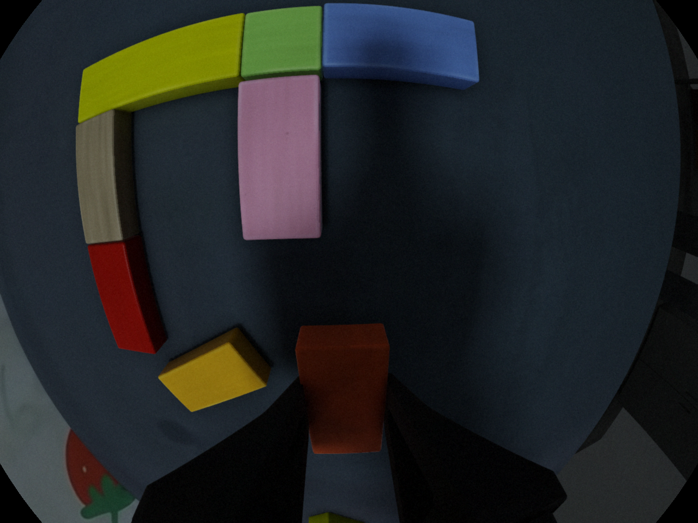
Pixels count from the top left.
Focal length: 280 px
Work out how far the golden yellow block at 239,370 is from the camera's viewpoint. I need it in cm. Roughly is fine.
Looks like 12 centimetres.

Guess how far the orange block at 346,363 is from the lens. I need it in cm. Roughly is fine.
I'd say 9 centimetres.

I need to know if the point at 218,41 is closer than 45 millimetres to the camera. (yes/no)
No.

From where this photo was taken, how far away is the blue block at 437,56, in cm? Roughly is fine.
It's roughly 8 centimetres from the lens.

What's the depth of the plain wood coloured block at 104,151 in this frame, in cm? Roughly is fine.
8 centimetres, roughly.

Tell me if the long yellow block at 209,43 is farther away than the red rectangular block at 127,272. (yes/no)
No.

